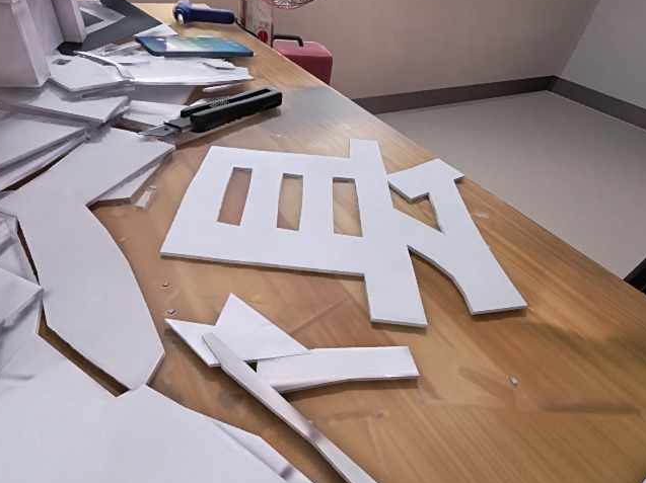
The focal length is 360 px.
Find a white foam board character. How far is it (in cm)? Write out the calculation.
Pixel: (379, 248)
Endpoints: (195, 174), (503, 270)
Span in the image = sqrt((503 - 195)^2 + (270 - 174)^2) = 323 px
True span: about 26.6 cm
Depth = focal length * true span / span in the image = 360 * 26.6 / 323 = 29.6 cm
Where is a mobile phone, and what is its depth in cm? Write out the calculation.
Pixel: (183, 46)
Endpoints: (141, 47), (246, 47)
Span in the image = 246 - 141 = 105 px
True span: about 16.4 cm
Depth = focal length * true span / span in the image = 360 * 16.4 / 105 = 56.2 cm
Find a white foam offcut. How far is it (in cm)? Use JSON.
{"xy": [120, 344], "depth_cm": 19.8}
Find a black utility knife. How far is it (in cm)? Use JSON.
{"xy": [204, 117], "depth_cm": 37.2}
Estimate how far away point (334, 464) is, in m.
0.163
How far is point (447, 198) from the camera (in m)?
0.334
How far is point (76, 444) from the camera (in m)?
0.156
